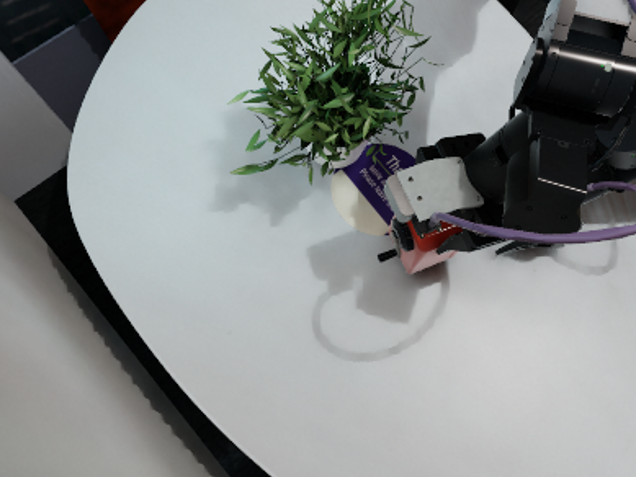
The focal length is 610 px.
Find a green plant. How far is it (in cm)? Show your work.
Pixel: (329, 121)
Edges: (285, 52), (401, 117)
Size in pixels = sqrt((401 - 285)^2 + (117 - 52)^2) = 133 px
Real size ≈ 13.8 cm
Depth = focal length * real size / size in pixels = 610 * 13.8 / 133 = 63.3 cm
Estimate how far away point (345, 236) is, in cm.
75.9
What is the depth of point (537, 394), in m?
0.689
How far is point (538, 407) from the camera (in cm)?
68.4
